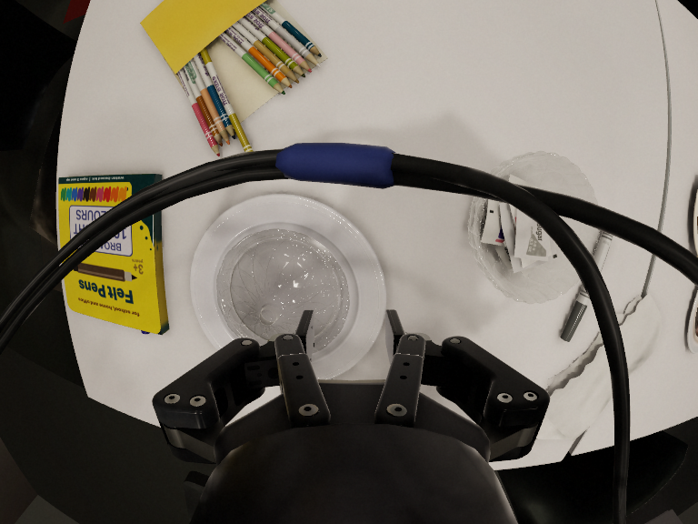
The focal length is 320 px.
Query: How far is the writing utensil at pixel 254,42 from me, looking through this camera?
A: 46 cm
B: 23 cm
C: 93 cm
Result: B: 23 cm
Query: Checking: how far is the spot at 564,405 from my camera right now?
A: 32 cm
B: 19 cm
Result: A: 32 cm
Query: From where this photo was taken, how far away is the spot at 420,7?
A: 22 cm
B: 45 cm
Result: A: 22 cm
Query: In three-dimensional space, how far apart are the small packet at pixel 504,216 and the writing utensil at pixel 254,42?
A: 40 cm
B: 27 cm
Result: B: 27 cm
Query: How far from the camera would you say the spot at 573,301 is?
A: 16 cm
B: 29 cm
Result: B: 29 cm
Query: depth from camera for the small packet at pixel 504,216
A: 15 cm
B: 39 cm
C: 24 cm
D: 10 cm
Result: C: 24 cm
